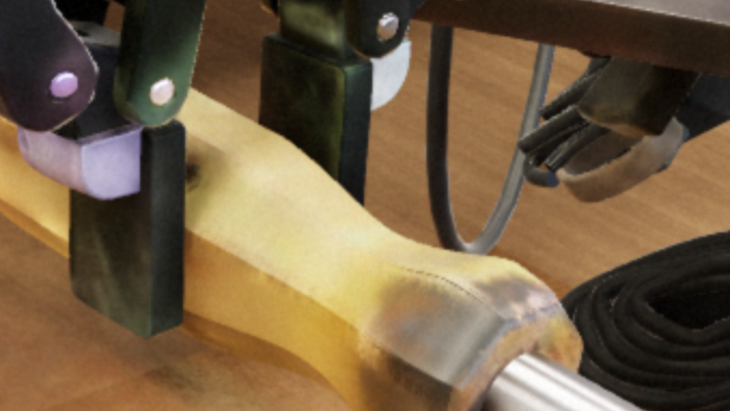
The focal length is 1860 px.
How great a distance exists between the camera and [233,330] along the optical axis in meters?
0.292

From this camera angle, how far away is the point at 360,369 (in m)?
0.272

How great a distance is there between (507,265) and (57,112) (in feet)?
0.227

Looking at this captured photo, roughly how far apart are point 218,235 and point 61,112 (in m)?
0.040

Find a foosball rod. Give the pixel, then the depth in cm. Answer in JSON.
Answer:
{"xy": [442, 371], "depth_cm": 26.0}

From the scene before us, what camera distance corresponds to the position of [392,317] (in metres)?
0.269

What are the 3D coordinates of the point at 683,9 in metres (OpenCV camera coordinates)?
(0.090, -0.056, 0.529)

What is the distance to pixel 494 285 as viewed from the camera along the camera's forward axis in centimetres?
26.8

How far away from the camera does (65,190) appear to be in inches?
12.30

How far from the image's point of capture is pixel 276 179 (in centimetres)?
29.5

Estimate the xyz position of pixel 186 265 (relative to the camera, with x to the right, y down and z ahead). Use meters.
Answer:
(-0.028, 0.010, 0.295)

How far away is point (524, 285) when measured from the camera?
0.271 metres

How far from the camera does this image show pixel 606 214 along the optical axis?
2.246 metres
